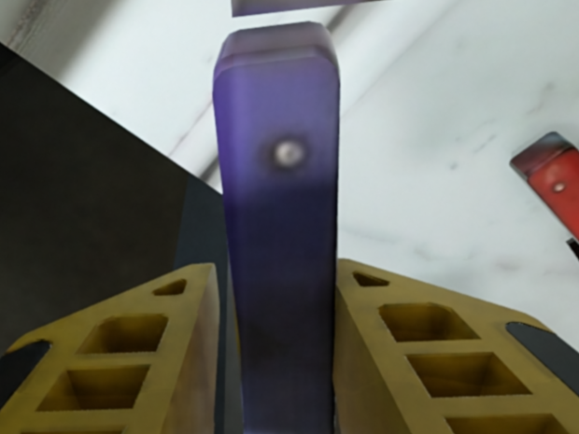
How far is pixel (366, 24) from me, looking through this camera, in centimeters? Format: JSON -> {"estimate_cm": 20.2}
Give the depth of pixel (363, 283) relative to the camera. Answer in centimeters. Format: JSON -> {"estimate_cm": 8.9}
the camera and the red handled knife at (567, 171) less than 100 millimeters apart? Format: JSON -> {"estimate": false}
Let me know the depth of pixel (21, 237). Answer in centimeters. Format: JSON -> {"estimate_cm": 124.4}
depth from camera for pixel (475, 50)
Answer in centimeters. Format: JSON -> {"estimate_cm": 21.6}
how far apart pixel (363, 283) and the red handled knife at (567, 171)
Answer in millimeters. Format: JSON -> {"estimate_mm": 191}
